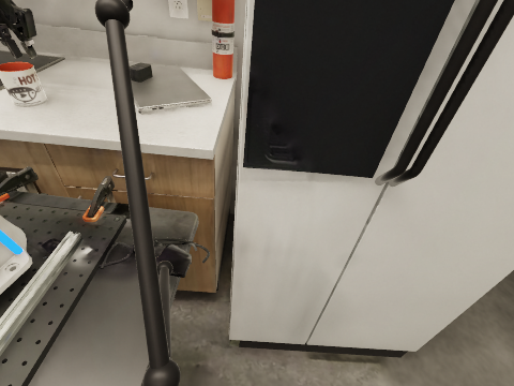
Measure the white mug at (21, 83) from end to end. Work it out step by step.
Physical size ≈ 12.7 cm
Edge pixels: (12, 62), (31, 106)
Size in pixels = sqrt((31 - 12)^2 + (106 - 62)^2) = 48 px
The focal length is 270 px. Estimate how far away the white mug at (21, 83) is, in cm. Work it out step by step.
Distance from the camera = focal length * physical size / size in pixels = 270 * 12.7 / 48 = 71.4 cm
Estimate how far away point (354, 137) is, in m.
0.485
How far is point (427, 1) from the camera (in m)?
0.355
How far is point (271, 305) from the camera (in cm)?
88.3
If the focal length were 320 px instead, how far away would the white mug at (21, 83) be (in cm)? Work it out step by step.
Distance from the camera = focal length * physical size / size in pixels = 320 * 12.7 / 48 = 84.7 cm
